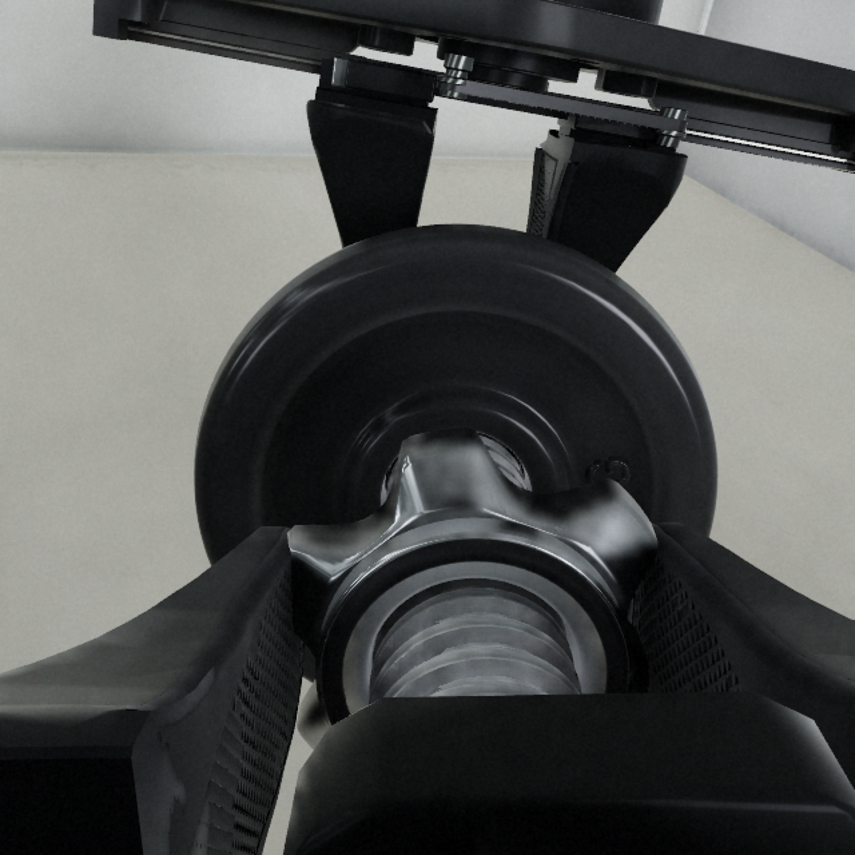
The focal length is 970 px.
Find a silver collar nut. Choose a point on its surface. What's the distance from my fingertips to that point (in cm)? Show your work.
Where the fingertips would meet: pixel (468, 588), depth ~ 13.2 cm
Silver collar nut: pixel (604, 545), depth ~ 11.5 cm
Ahead = object depth - fingertip depth = 11.5 - 13.2 = -1.7 cm
Right of the fingertips ~ 1.6 cm
Down from the fingertips ~ -0.8 cm
Total distance = sqrt(ahead**2 + right**2 + down**2) = sqrt((-1.7)**2 + 1.6**2 + (-0.8)**2) = 2.5 cm
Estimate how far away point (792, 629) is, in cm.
8.9
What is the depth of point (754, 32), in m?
0.762
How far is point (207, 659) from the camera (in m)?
0.082
